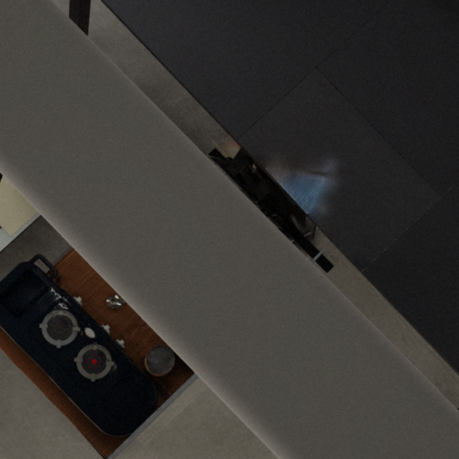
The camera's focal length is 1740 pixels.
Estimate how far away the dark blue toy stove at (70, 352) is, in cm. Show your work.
Physical span ≈ 16.5 cm
Edge pixels: (47, 375), (99, 325)
Apparent span = √((99 - 47)² + (375 - 325)²) = 72 px
Distance = focal length × physical span / apparent span = 1740 × 16.5 / 72 = 398.8 cm
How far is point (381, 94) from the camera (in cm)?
409.1
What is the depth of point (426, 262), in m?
4.030
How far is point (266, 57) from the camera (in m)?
4.098
